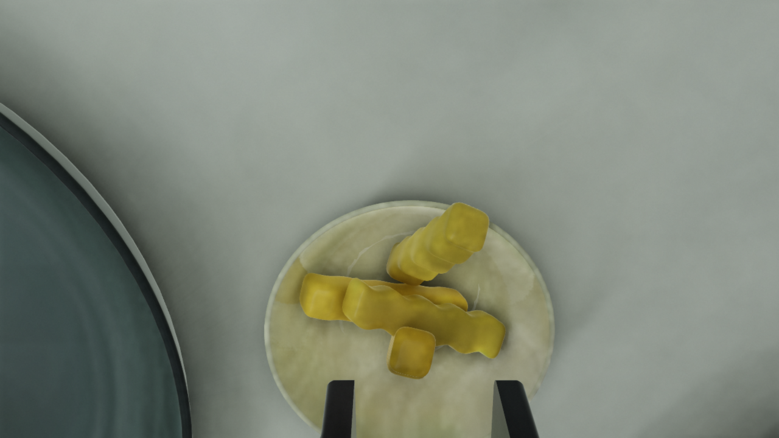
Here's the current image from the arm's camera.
What's the approach-axis offset to the toy fry located at (410, 343) from the fingertips? I need it in inches. Reply in plain English.
Answer: Roughly 1.1in ahead of the tips.
In which lateral direction, left or right, does pixel (210, 224) sit relative to the gripper? Reply in plain English.
Answer: I'd say left.
how far r the fingers from pixel (423, 98)
I need it in inches. Reply in plain English.
Answer: I estimate 3.9in.
how far forward along the tool axis is pixel (210, 224) relative to the finger tips
I need it in inches. Reply in plain English.
Answer: I'd say 3.2in.
Is the separation between pixel (279, 370) and the tool tip below 3.2in?
Answer: yes
